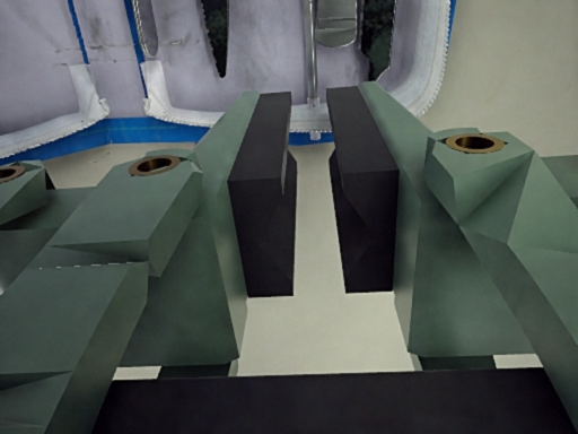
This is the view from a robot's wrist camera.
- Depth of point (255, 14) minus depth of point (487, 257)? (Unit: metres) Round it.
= 0.07
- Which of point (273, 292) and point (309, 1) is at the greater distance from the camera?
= point (309, 1)
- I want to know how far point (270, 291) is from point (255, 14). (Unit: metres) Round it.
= 0.07
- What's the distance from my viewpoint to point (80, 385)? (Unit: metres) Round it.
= 0.02
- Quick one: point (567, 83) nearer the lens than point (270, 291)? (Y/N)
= N.
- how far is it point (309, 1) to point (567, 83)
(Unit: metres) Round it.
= 0.07
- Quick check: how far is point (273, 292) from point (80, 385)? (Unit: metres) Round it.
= 0.04
